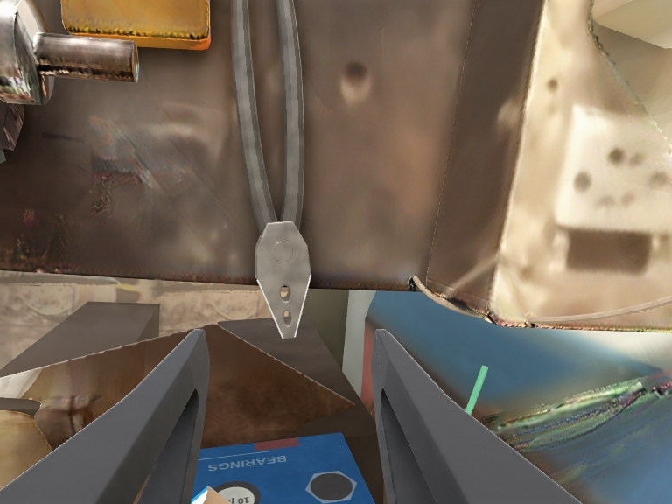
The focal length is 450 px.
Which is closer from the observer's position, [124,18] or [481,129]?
[124,18]

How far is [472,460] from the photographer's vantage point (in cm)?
6.8

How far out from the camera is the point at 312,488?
421 mm

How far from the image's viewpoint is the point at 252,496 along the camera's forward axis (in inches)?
16.08

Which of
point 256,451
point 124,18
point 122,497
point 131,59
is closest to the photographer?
point 122,497

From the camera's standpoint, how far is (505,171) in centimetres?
18.3

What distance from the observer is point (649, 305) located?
0.515 ft

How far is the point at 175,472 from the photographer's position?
0.316 feet

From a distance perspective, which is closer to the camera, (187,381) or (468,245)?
(187,381)

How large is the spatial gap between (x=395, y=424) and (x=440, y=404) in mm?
28

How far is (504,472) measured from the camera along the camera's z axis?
66mm

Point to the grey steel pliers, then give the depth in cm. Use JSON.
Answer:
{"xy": [276, 248], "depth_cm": 20.7}

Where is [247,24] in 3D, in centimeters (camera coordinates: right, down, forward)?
(-3.9, -10.0, 19.5)

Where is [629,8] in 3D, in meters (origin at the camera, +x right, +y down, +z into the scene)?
(0.098, -0.082, 0.161)

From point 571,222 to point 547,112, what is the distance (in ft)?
0.144

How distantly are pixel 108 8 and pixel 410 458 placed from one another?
195mm

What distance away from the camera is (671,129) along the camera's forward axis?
19.0 cm

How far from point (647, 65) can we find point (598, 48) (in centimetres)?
2.2
